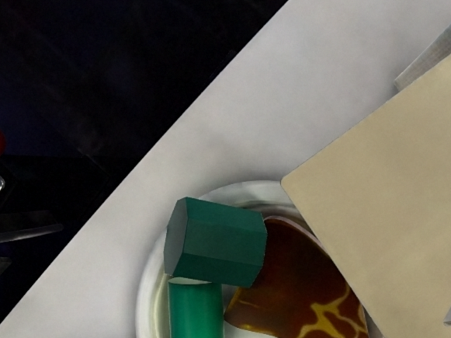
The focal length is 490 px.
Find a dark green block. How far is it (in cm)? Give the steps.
Location: (227, 252)
Endpoints: (209, 282), (222, 204)
Size in the image = √((222 − 209)² + (282 − 204)²) = 79 px
Real size ≈ 3.7 cm
Depth = focal length × real size ÷ size in the image = 490 × 3.7 ÷ 79 = 22.9 cm
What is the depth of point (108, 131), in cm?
108.3
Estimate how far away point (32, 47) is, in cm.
112.8
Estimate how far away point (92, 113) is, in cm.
109.1
